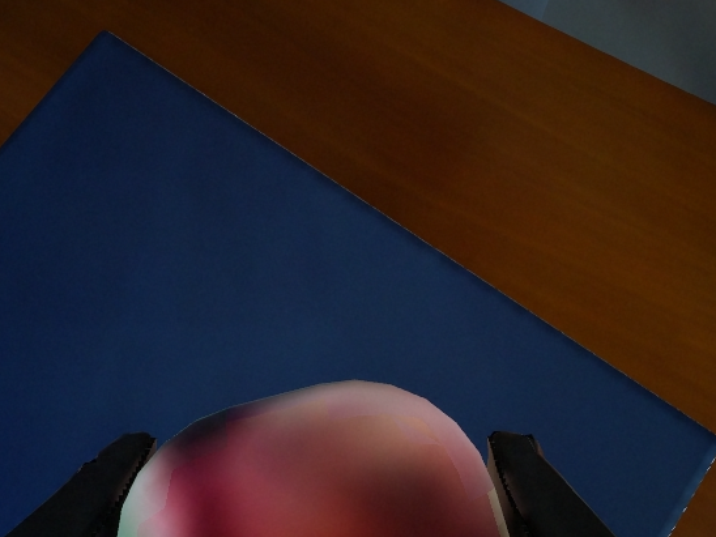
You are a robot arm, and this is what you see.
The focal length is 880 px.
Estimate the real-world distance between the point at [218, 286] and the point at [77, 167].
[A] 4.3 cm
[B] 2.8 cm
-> A
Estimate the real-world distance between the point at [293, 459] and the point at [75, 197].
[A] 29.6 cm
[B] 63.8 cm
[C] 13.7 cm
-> C
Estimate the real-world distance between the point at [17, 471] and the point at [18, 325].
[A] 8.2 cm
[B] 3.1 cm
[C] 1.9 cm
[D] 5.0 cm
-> B
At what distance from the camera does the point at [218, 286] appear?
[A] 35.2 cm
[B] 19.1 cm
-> B
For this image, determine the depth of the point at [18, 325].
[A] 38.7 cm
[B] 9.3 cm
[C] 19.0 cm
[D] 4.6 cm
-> C
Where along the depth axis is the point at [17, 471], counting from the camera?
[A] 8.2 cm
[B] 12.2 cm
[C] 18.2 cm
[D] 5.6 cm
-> C
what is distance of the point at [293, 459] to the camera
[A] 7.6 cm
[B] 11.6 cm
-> A
